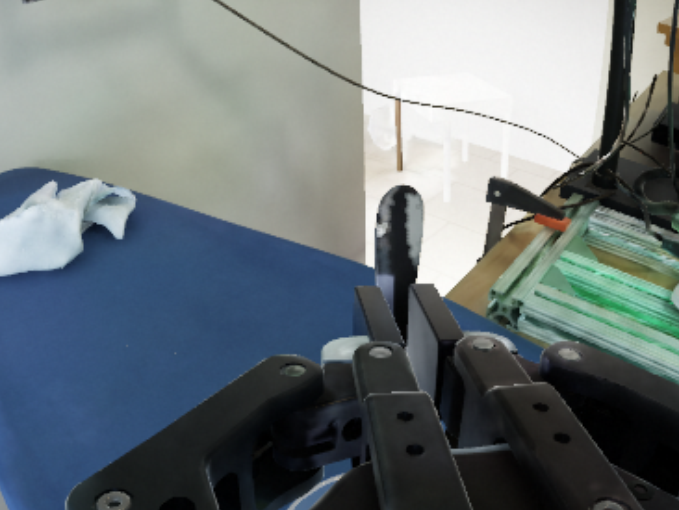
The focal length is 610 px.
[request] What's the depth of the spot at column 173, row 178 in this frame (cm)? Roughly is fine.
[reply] I'd say 91 centimeters.
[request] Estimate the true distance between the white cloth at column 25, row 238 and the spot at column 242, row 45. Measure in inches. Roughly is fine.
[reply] About 22 inches, straight-line.
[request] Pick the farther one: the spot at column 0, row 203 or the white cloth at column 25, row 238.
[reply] The spot at column 0, row 203 is the farther one.
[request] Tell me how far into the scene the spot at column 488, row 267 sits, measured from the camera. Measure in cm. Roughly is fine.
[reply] Somewhere near 67 centimeters.
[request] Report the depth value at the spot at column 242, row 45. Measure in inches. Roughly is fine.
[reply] Estimated at 36 inches.
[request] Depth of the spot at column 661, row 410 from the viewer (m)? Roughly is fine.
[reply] Approximately 0.10 meters.
